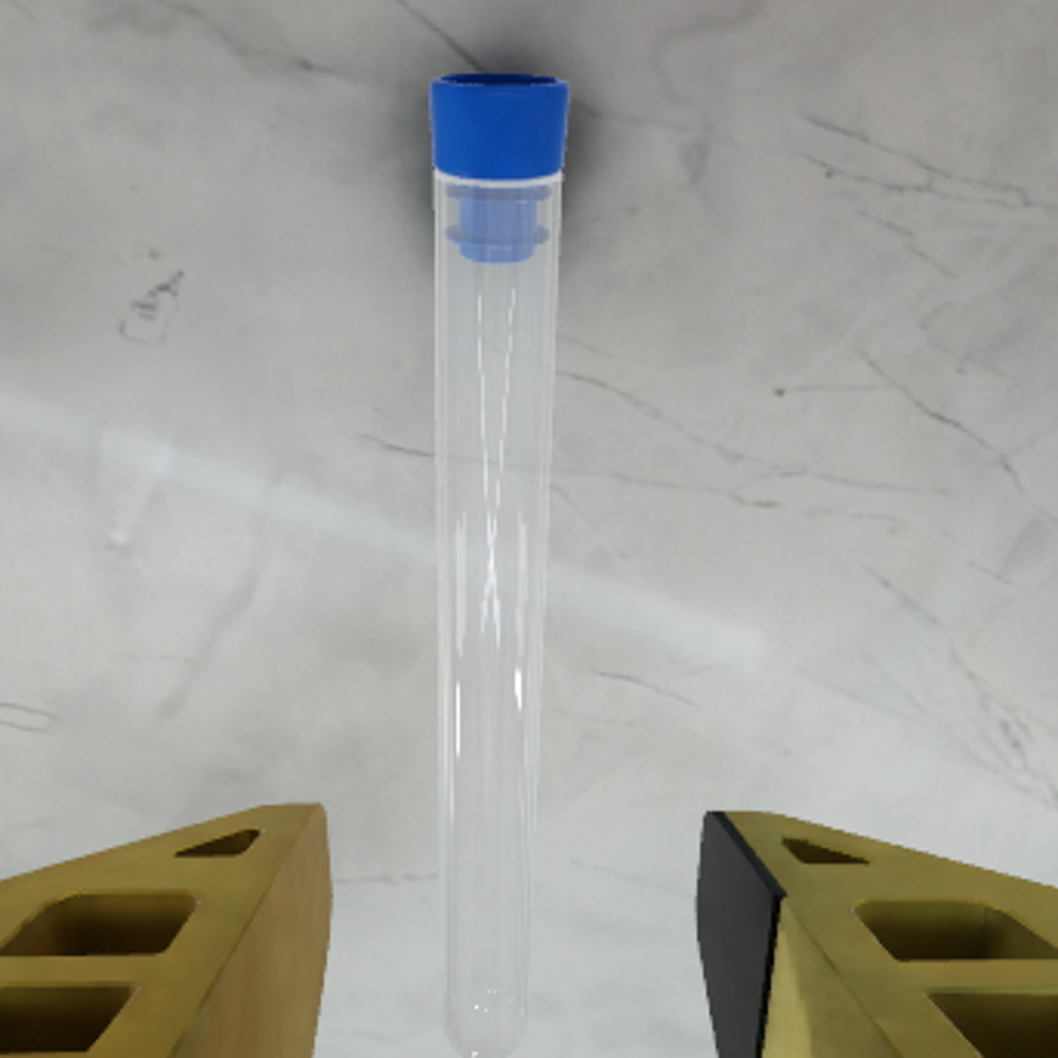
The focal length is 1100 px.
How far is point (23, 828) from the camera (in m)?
0.183
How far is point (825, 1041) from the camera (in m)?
0.067
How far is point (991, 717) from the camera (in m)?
0.175
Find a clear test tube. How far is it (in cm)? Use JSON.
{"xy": [491, 402], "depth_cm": 13.4}
